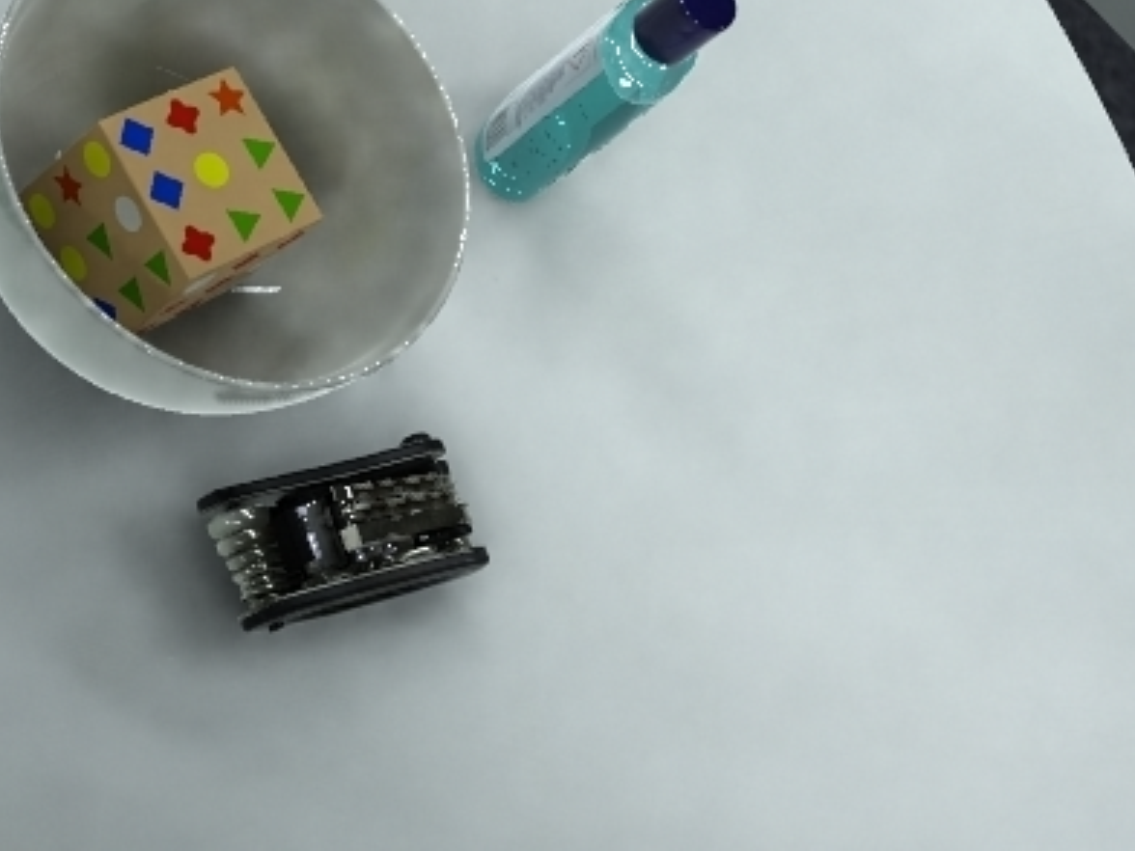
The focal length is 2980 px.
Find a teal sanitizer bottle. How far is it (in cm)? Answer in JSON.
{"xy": [606, 53], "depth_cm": 95.4}
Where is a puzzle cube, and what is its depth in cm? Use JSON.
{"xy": [146, 230], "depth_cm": 85.7}
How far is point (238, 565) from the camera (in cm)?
87.2
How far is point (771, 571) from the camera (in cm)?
101.5
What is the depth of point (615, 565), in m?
0.978
